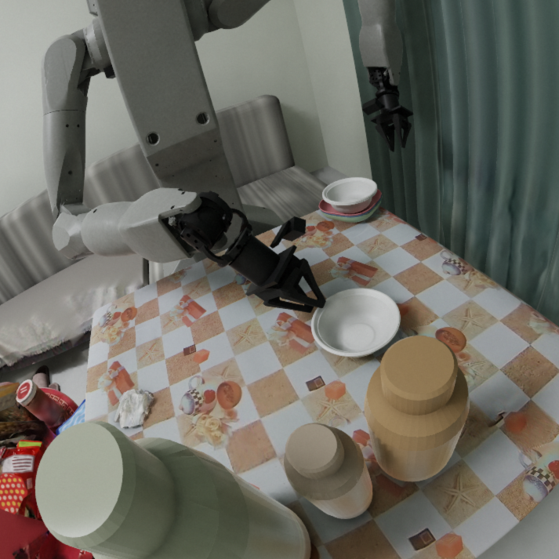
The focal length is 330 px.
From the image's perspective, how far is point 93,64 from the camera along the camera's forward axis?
22.95 inches

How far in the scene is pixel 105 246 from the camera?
55.5 centimetres

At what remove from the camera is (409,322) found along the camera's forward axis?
1.683 ft

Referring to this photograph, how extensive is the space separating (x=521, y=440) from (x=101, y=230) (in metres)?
0.72

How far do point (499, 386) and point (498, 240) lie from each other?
656 millimetres

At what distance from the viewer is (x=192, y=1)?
0.56m

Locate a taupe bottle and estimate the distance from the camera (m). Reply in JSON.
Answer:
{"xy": [342, 495], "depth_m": 0.227}

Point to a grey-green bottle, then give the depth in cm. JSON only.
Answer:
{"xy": [238, 553], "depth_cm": 16.8}

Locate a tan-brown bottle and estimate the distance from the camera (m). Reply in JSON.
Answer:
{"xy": [436, 444], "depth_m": 0.218}

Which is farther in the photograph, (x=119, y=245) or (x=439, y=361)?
(x=119, y=245)

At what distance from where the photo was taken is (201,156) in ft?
2.50

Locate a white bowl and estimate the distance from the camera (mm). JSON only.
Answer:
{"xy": [361, 326], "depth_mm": 533}

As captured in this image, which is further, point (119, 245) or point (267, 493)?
point (119, 245)

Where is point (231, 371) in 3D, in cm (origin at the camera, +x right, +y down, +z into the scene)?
(-8.2, 15.3, 54.3)

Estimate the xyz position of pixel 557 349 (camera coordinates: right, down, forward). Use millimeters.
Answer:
(410, 119, 371)

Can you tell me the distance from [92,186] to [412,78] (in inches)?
69.13

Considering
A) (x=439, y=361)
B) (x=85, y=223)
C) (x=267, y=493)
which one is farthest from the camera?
(x=85, y=223)

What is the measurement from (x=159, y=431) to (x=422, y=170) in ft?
3.70

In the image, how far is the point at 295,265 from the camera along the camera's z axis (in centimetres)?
49.0

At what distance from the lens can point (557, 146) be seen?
1.879ft

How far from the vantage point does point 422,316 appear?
513mm
